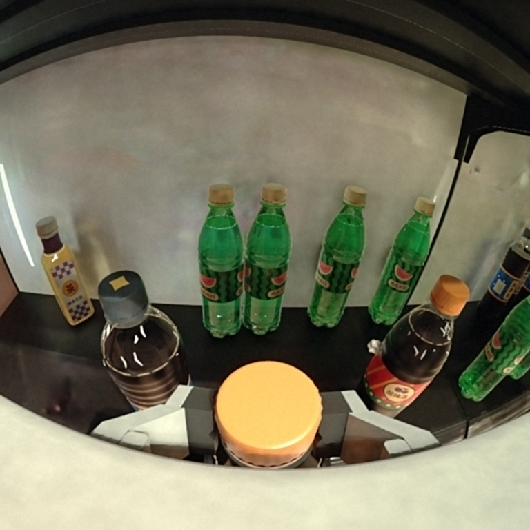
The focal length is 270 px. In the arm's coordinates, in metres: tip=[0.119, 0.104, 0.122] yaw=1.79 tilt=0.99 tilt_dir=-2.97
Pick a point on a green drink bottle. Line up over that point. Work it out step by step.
Green drink bottle: at (511, 346)
Where the gripper would land: (261, 429)
Offset right in the picture ≈ 0.338 m
Offset up in the picture ≈ 0.102 m
Picture right, in the arm's axes = (cos(yaw), sin(yaw)) = (cos(1.79), sin(1.79)) = (-0.217, 0.976)
Picture up, in the arm's axes = (-sin(yaw), cos(yaw)) = (-0.976, -0.217)
Move = offset right * picture right + offset up * picture up = 0.338 * (-0.217, 0.976) + 0.102 * (-0.976, -0.217) = (-0.173, 0.308) m
Goal = tip + move = (0.119, 0.104) + (-0.173, 0.308) = (-0.054, 0.412) m
Distance to move = sqrt((-0.173)^2 + 0.308^2) = 0.353 m
Lined up already (within 0.02 m)? 0.353 >= 0.02, so no
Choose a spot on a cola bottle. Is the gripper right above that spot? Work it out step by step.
Cola bottle: at (397, 352)
Where the gripper would land: (261, 429)
Offset right in the picture ≈ 0.117 m
Offset up in the picture ≈ 0.083 m
Picture right, in the arm's axes = (cos(yaw), sin(yaw)) = (cos(1.79), sin(1.79)) = (-0.217, 0.976)
Picture up, in the arm's axes = (-sin(yaw), cos(yaw)) = (-0.976, -0.217)
Move = offset right * picture right + offset up * picture up = 0.117 * (-0.217, 0.976) + 0.083 * (-0.976, -0.217) = (-0.106, 0.096) m
Goal = tip + move = (0.119, 0.104) + (-0.106, 0.096) = (0.013, 0.200) m
Distance to move = sqrt((-0.106)^2 + 0.096^2) = 0.143 m
Lined up (within 0.02 m)? 0.143 >= 0.02, so no
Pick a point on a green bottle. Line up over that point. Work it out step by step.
Green bottle: at (341, 252)
Where the gripper would land: (261, 429)
Offset right in the picture ≈ 0.105 m
Offset up in the picture ≈ 0.260 m
Picture right, in the arm's axes = (cos(yaw), sin(yaw)) = (cos(1.79), sin(1.79)) = (-0.217, 0.976)
Picture up, in the arm's axes = (-sin(yaw), cos(yaw)) = (-0.976, -0.217)
Move = offset right * picture right + offset up * picture up = 0.105 * (-0.217, 0.976) + 0.260 * (-0.976, -0.217) = (-0.277, 0.046) m
Goal = tip + move = (0.119, 0.104) + (-0.277, 0.046) = (-0.158, 0.150) m
Distance to move = sqrt((-0.277)^2 + 0.046^2) = 0.281 m
Lined up already (within 0.02 m)? 0.281 >= 0.02, so no
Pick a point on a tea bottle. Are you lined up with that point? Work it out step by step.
Tea bottle: at (70, 276)
Where the gripper would land: (261, 429)
Offset right in the picture ≈ -0.302 m
Offset up in the picture ≈ 0.225 m
Picture right, in the arm's axes = (cos(yaw), sin(yaw)) = (cos(1.79), sin(1.79)) = (-0.217, 0.976)
Picture up, in the arm's axes = (-sin(yaw), cos(yaw)) = (-0.976, -0.217)
Move = offset right * picture right + offset up * picture up = -0.302 * (-0.217, 0.976) + 0.225 * (-0.976, -0.217) = (-0.154, -0.344) m
Goal = tip + move = (0.119, 0.104) + (-0.154, -0.344) = (-0.035, -0.240) m
Distance to move = sqrt((-0.154)^2 + (-0.344)^2) = 0.377 m
Lined up (within 0.02 m)? 0.377 >= 0.02, so no
